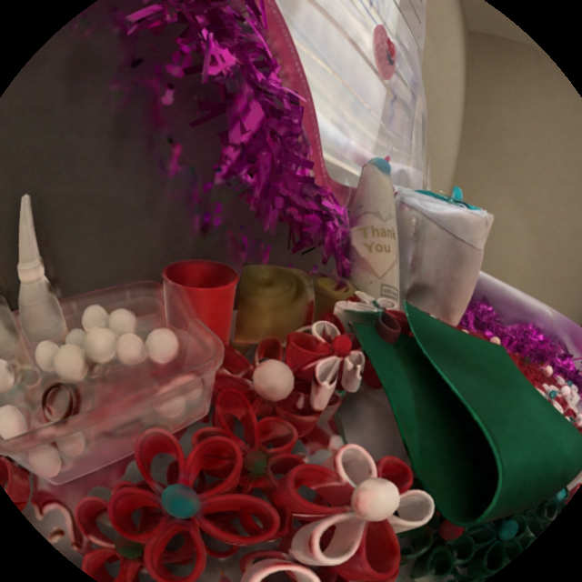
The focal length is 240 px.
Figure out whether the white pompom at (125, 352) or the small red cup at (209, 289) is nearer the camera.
white pompom
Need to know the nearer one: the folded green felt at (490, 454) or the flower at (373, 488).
flower
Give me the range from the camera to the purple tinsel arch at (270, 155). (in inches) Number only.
4.5
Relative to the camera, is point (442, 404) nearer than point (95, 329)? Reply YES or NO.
NO.
